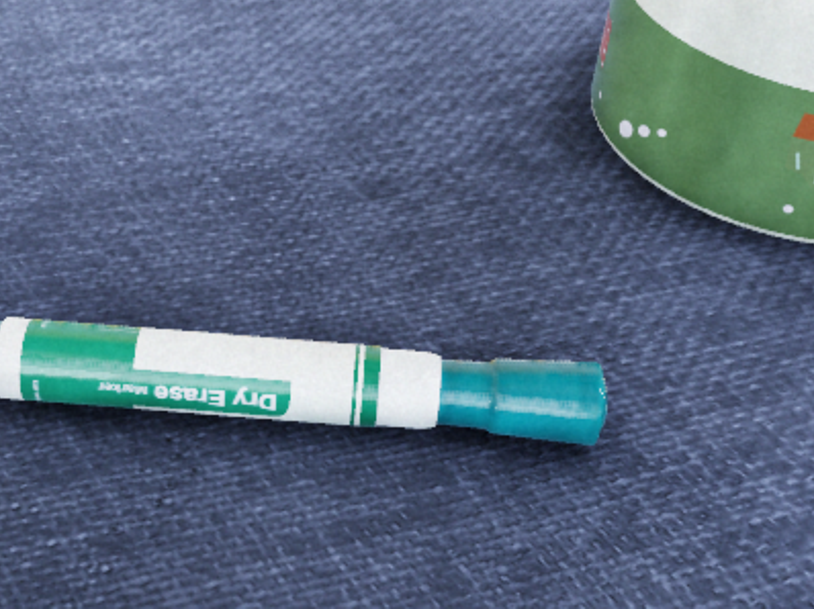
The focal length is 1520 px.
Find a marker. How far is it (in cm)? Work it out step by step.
Position in the image: (111, 381)
Endpoints: (205, 414), (212, 333)
Size in the image = sqrt((212 - 205)**2 + (414 - 333)**2) = 81 px
Real size ~ 1.7 cm
Distance from the camera = focal length * real size / size in the image = 1520 * 1.7 / 81 = 31.9 cm
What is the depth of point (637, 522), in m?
0.312
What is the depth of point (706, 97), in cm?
38.4
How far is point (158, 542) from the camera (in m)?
0.299
